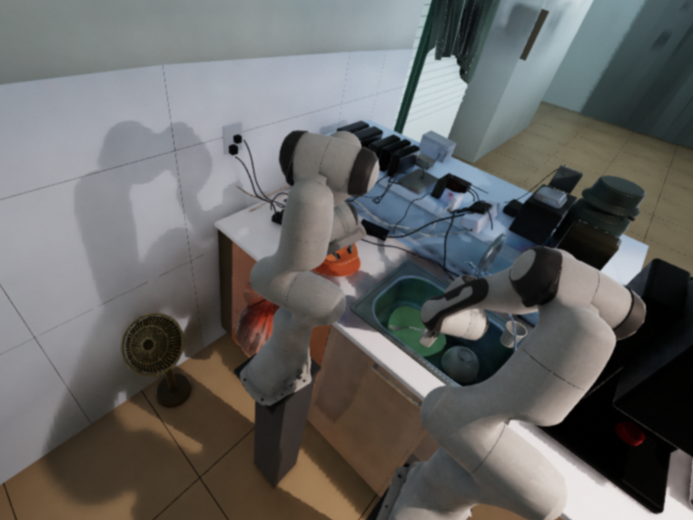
the floor fan at 153,341 distance from viewpoint	139.9 cm.
the surface at 76,60 observed depth	83.8 cm.
Euclidean the surface at 166,48–the floor fan at 153,341	108.1 cm.
the surface at 166,48 depth from viewpoint	99.9 cm.
the surface at 545,351 distance from the surface at 294,423	95.3 cm.
